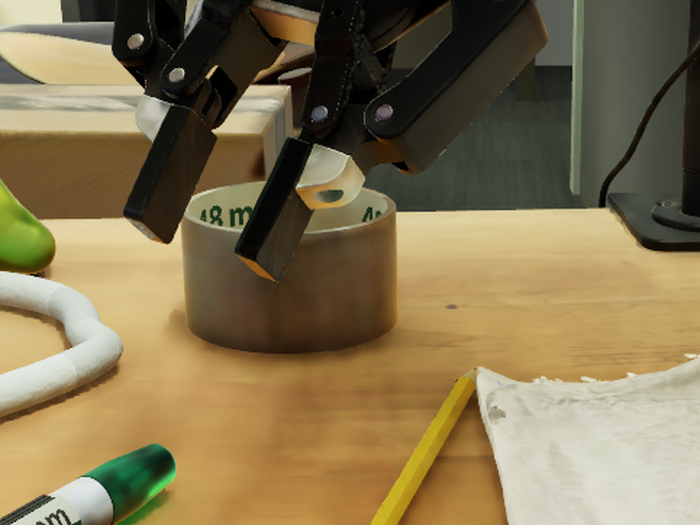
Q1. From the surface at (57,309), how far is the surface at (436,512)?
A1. About 223 mm.

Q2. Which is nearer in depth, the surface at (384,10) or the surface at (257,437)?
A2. The surface at (384,10) is in front.

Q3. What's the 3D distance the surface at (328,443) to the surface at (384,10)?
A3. Looks like 159 mm.

